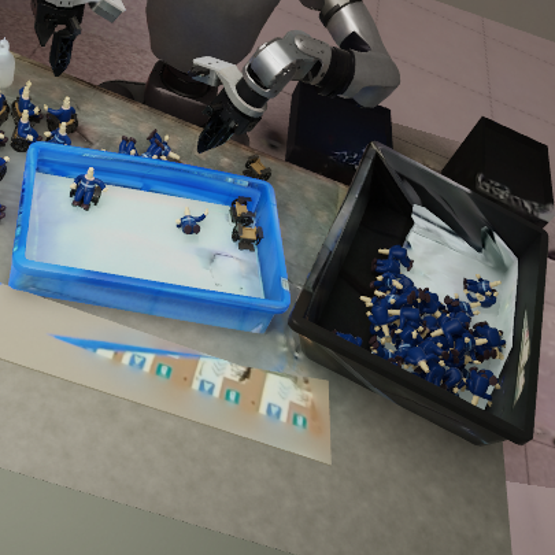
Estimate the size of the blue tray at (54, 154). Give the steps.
Actual size ≈ 36.9 cm
Edges: (17, 213), (284, 259)
Size in the image = sqrt((284 - 17)^2 + (259 - 213)^2) = 271 px
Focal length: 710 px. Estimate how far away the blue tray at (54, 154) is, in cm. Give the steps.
Distance from the camera = focal length * actual size / size in the image = 710 * 36.9 / 271 = 96.7 cm
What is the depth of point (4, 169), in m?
1.001
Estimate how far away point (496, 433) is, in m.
0.891
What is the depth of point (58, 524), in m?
0.745
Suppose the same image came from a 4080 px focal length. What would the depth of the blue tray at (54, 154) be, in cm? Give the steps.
Distance from the camera = focal length * actual size / size in the image = 4080 * 36.9 / 271 = 555.5 cm
